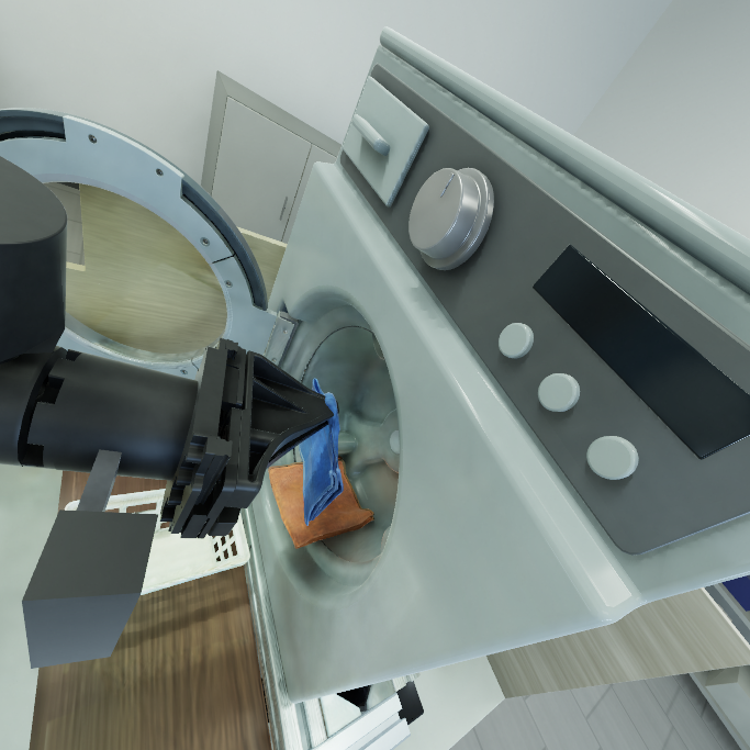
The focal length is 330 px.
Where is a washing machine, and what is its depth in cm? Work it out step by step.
Location: (581, 399)
Edge pixels: (513, 99), (641, 604)
Apparent size = √((641 − 513)² + (604 − 99)²) = 521 px
Real size ≈ 22.1 cm
Distance from the camera = focal length × real size ÷ apparent size = 330 × 22.1 ÷ 521 = 14.0 cm
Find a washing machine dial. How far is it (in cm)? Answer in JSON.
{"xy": [434, 225], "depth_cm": 17.0}
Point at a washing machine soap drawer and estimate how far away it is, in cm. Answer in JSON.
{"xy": [383, 133], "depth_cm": 22.9}
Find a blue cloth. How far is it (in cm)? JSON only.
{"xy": [325, 449], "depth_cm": 29.7}
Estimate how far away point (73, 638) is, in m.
0.12
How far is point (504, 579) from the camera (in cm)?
14.0
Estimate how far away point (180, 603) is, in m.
0.35
